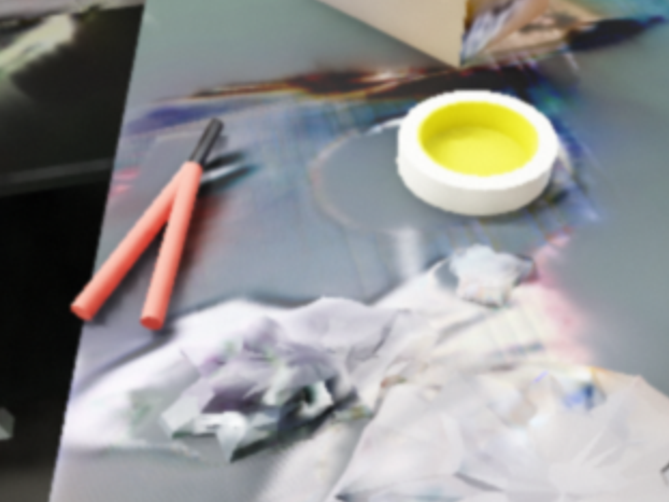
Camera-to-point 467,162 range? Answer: Roughly 403 millimetres.
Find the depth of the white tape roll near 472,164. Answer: Roughly 401 millimetres.
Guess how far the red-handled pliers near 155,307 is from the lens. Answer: Roughly 319 millimetres.
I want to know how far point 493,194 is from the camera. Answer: Roughly 360 millimetres.
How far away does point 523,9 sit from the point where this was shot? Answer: Roughly 502 millimetres.
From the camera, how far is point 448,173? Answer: Roughly 368 millimetres.
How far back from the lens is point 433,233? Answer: Roughly 363 millimetres.
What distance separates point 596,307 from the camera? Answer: Roughly 320 millimetres.
